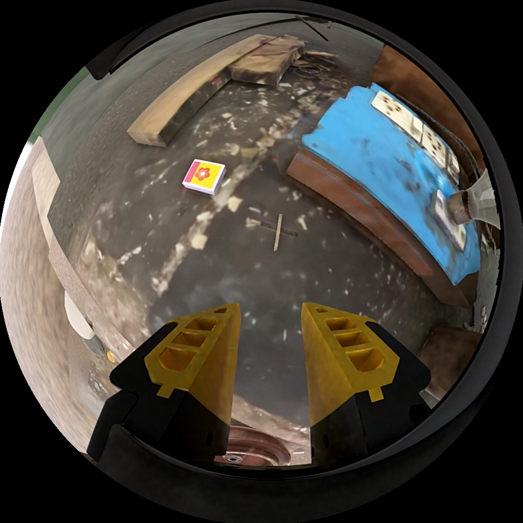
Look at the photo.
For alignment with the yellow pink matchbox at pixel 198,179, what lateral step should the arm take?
Just about 65 mm to the left.
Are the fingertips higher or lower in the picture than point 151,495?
In the picture, the fingertips appear higher than point 151,495.
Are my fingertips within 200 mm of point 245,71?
Nope
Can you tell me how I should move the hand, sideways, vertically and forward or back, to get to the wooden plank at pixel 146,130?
Estimate: 135 mm to the left, 126 mm up and 118 mm forward.
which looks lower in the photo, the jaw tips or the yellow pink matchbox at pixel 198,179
In the photo, the jaw tips appear lower than the yellow pink matchbox at pixel 198,179.
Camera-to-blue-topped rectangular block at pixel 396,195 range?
Estimated at 101 mm.
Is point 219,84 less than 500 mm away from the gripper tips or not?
Yep
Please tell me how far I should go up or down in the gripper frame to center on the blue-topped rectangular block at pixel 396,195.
That's 60 mm up, gripper frame.
